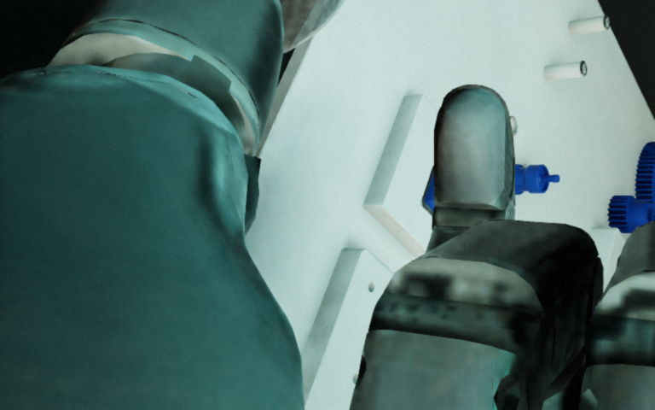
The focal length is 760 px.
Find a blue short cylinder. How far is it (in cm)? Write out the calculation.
Position in the image: (538, 177)
Edges: (537, 165), (537, 193)
Apparent size = 193 - 165 = 28 px
True size ~ 1.3 cm
Distance = focal length * true size / apparent size = 760 * 1.3 / 28 = 35.3 cm
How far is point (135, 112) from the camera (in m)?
0.063
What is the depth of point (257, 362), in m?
0.050
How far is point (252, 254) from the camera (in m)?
0.227
